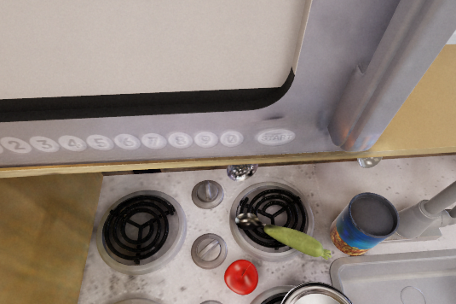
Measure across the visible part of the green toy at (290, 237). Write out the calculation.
Physical span ~ 14.1 cm
Opposite edges: (236, 216), (330, 253)
Apparent span = sqrt((330 - 236)**2 + (253 - 216)**2) = 101 px
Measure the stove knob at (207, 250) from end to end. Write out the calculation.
Physical span ~ 3.4 cm
Opposite edges: (196, 250), (220, 250)
Apparent span = 220 - 196 = 24 px
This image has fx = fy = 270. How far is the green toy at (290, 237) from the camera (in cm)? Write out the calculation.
Depth = focal length * physical span / apparent span = 270 * 14.1 / 101 = 37.7 cm
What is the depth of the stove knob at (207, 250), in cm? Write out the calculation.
Depth = focal length * physical span / apparent span = 270 * 3.4 / 24 = 38.2 cm
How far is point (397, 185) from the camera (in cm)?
45.9
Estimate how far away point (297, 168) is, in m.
0.474
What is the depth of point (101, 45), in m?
0.120
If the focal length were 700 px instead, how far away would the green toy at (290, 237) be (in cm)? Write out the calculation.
Depth = focal length * physical span / apparent span = 700 * 14.1 / 101 = 97.7 cm
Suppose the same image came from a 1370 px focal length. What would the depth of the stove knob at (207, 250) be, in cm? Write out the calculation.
Depth = focal length * physical span / apparent span = 1370 * 3.4 / 24 = 194.1 cm
